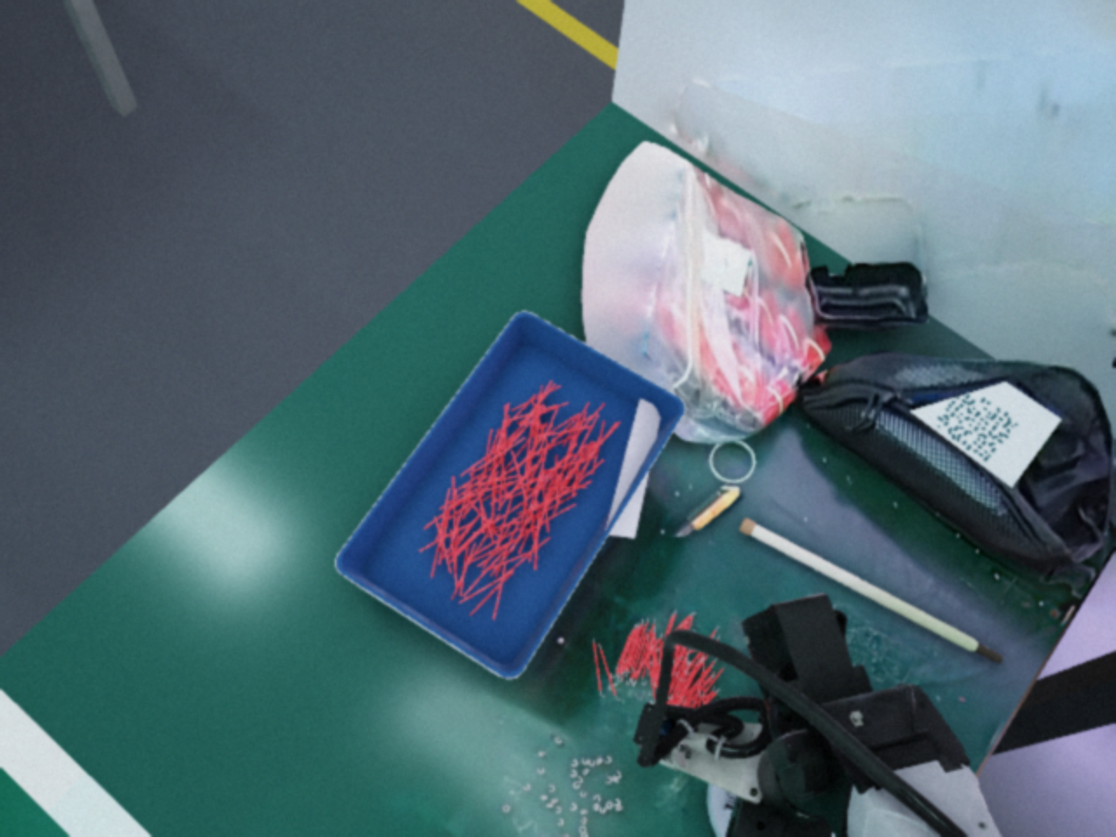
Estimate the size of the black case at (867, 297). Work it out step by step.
Actual size ≈ 11.0 cm
Opposite edges: (810, 301), (927, 294)
Size in the image = sqrt((927 - 810)^2 + (301 - 294)^2) = 117 px
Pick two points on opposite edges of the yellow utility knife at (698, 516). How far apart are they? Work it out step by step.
Actual size ≈ 7.3 cm
Opposite edges: (675, 536), (736, 486)
Size in the image = sqrt((736 - 675)^2 + (536 - 486)^2) = 79 px
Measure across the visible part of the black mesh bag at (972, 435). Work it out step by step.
Actual size ≈ 15.1 cm
Opposite edges: (925, 503), (1025, 361)
Size in the image = sqrt((1025 - 925)^2 + (503 - 361)^2) = 174 px
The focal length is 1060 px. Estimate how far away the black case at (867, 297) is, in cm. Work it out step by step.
Depth = focal length * actual size / size in the image = 1060 * 11.0 / 117 = 99.7 cm
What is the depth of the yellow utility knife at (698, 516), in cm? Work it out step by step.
Depth = focal length * actual size / size in the image = 1060 * 7.3 / 79 = 97.9 cm
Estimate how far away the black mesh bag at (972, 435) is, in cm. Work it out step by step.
Depth = focal length * actual size / size in the image = 1060 * 15.1 / 174 = 92.0 cm
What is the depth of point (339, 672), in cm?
85.7
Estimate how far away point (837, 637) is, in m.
0.650
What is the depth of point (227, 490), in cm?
91.3
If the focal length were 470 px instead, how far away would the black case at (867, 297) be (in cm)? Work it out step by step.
Depth = focal length * actual size / size in the image = 470 * 11.0 / 117 = 44.2 cm
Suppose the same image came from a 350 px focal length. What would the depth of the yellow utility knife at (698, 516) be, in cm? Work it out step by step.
Depth = focal length * actual size / size in the image = 350 * 7.3 / 79 = 32.3 cm
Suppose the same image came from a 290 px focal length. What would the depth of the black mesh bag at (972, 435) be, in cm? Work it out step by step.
Depth = focal length * actual size / size in the image = 290 * 15.1 / 174 = 25.2 cm
